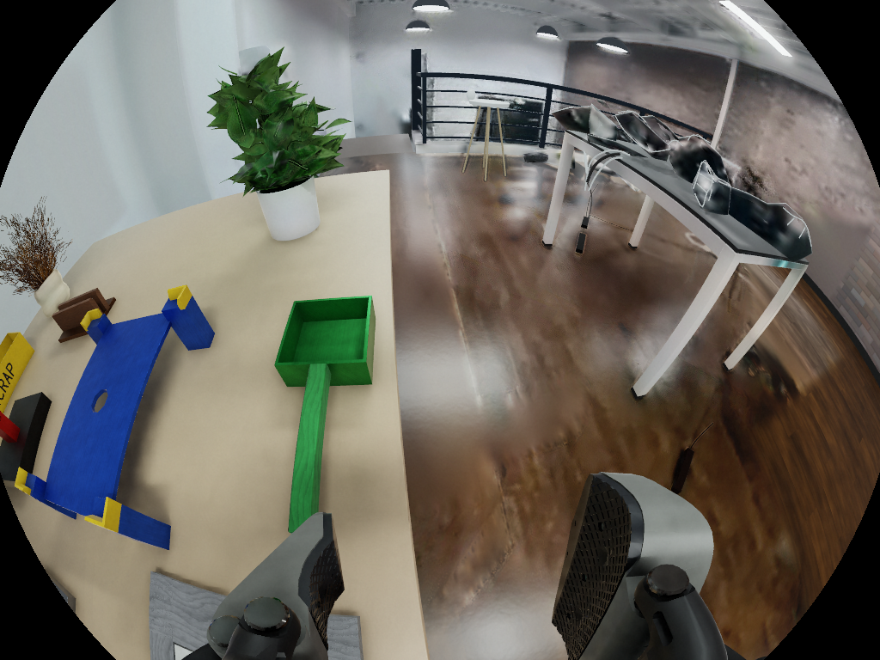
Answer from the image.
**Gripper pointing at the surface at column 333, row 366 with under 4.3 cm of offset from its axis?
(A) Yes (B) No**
B

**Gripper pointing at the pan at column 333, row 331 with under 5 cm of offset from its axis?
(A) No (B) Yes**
A

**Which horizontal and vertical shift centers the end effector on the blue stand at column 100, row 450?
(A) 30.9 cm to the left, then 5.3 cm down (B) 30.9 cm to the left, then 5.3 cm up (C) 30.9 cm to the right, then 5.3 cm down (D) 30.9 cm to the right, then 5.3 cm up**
A

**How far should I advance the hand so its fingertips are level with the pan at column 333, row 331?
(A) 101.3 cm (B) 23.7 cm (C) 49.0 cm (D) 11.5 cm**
B

